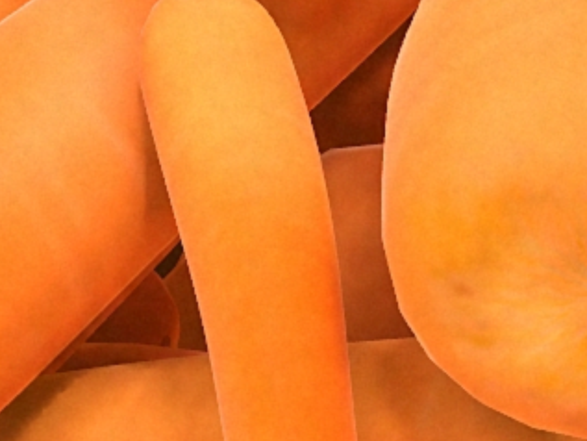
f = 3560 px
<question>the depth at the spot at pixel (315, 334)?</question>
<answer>Its depth is about 0.403 meters.</answer>
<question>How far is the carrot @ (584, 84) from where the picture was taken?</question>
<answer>About 0.374 meters from the camera.</answer>
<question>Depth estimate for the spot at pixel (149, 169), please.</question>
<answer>Depth: 0.449 meters.</answer>
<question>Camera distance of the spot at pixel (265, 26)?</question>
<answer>It's 0.444 meters away.</answer>
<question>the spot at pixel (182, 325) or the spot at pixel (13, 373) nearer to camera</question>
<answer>It's the spot at pixel (13, 373).</answer>
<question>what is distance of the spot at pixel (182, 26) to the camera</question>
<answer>I'd estimate 0.442 meters.</answer>
